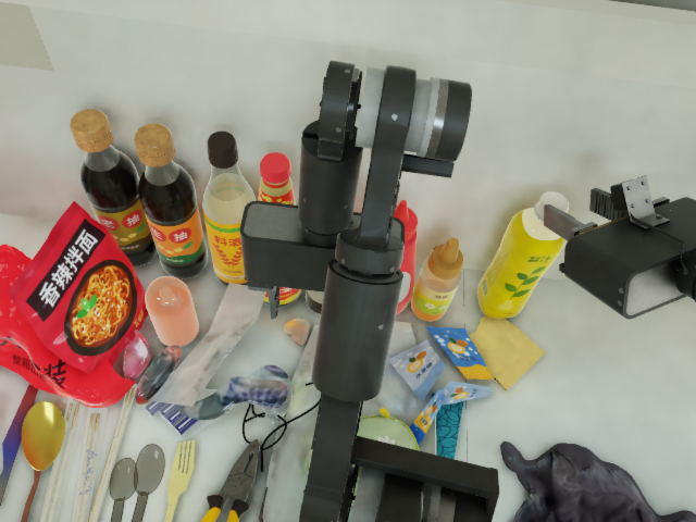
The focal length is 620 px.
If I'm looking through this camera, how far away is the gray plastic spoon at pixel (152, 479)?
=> 663mm.
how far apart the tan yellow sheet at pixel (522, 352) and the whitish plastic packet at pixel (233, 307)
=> 366mm.
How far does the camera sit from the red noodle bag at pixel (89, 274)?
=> 668mm.
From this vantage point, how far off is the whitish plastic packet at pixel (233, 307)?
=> 739mm.
